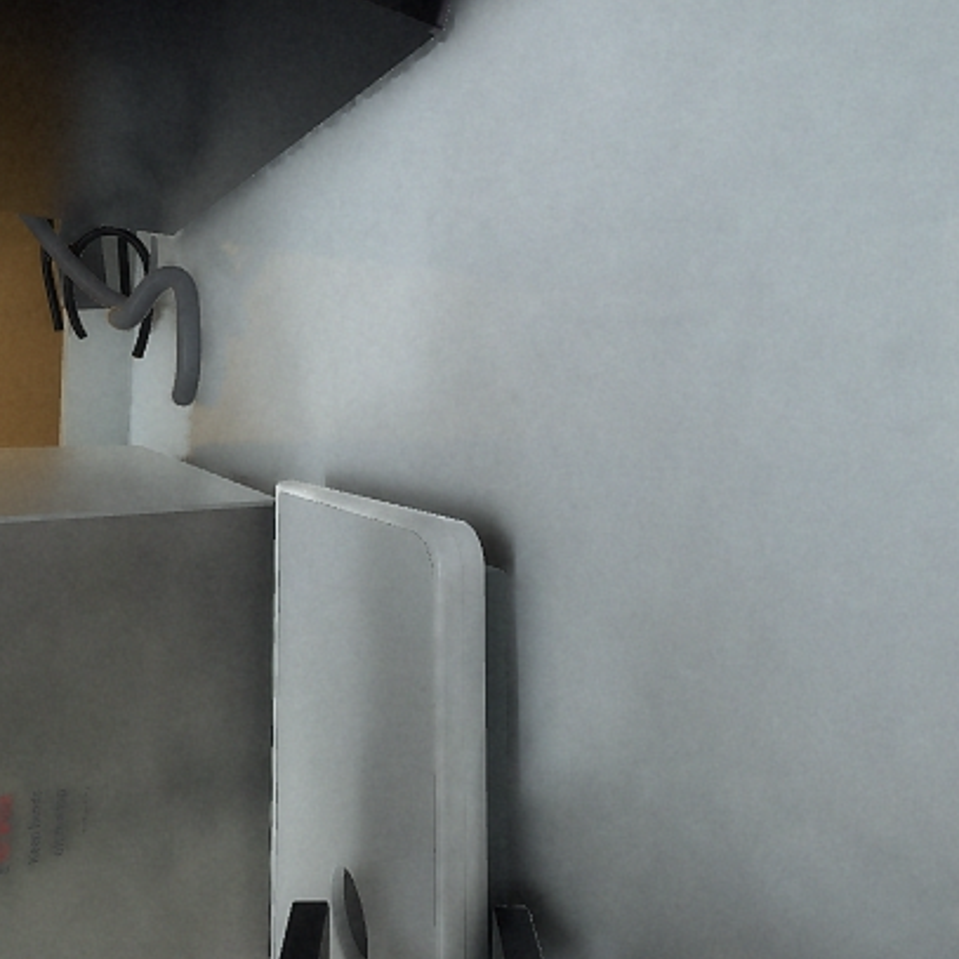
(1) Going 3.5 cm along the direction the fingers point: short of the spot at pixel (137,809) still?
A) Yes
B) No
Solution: A
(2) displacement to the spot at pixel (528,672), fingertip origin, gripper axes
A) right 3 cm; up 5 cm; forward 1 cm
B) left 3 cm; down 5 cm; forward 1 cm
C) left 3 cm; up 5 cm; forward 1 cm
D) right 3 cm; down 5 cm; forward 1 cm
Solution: A
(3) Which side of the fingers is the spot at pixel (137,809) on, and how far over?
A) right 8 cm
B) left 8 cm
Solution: B
